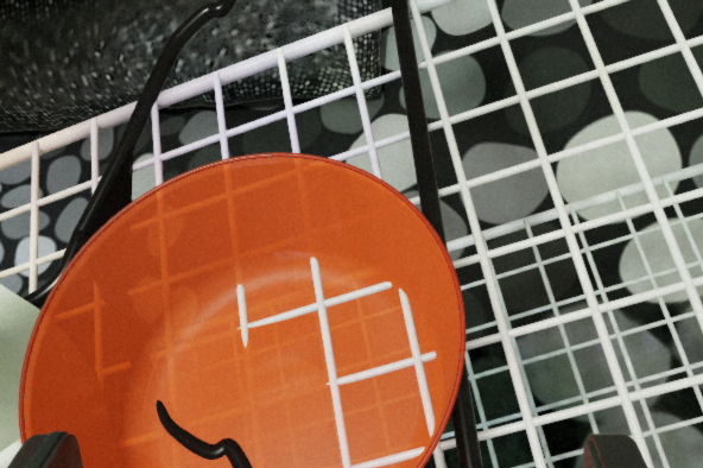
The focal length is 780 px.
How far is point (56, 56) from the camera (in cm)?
73.9
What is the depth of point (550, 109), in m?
0.669
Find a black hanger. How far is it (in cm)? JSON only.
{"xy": [118, 185], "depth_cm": 29.1}
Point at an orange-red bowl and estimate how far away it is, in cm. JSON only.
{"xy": [202, 240], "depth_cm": 24.7}
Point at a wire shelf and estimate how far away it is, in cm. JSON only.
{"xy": [418, 7], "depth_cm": 29.1}
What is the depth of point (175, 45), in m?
0.310
